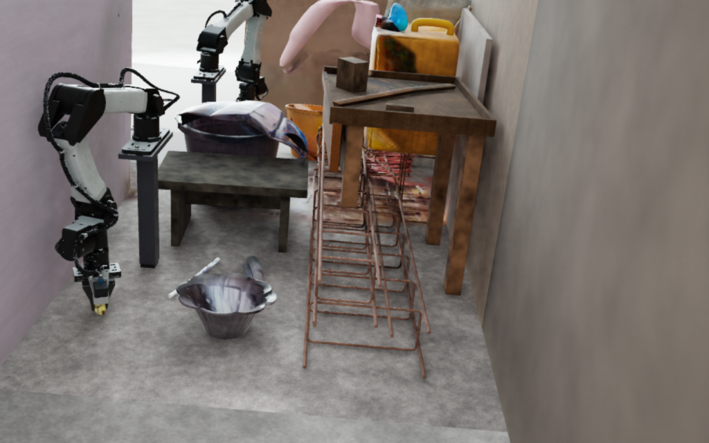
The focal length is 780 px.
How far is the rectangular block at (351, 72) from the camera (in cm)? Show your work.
True size ≈ 9.9 cm
Opposite edges: (350, 92), (353, 57)
Size in the image = √((353 - 350)² + (92 - 57)²) = 35 px
Distance = focal length · true size / size in the image = 780 · 9.9 / 35 = 220.6 cm
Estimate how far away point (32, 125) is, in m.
1.611
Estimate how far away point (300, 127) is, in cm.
291.8
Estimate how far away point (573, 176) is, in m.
1.248
